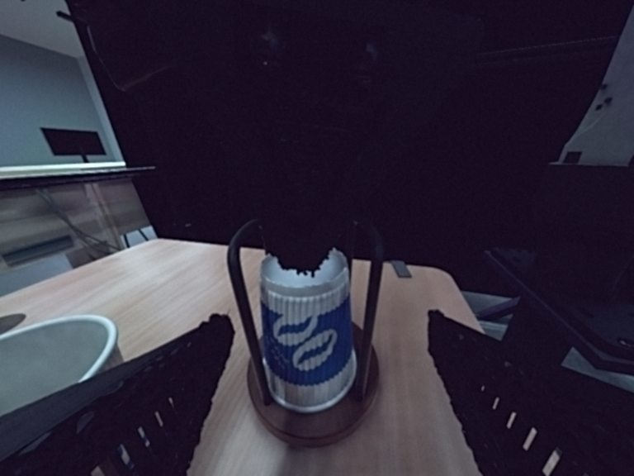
1. Determine how far the end effector tips are from the spot at pixel (350, 421). (Unit: centimetres)
8.3
2. Find the offset of the spot at pixel (376, 270) from the fingertip point, expressed in the gripper frame. (Unit: centimetres)
right 2.4, up 2.2 and forward 1.1
3. What's the approach distance from the fingertips to the spot at pixel (589, 278)? (Unit: centimetres)
11.5
4. Measure the sideways offset of the spot at pixel (589, 278) from the jaws. (Unit: centimetres)
right 27.9
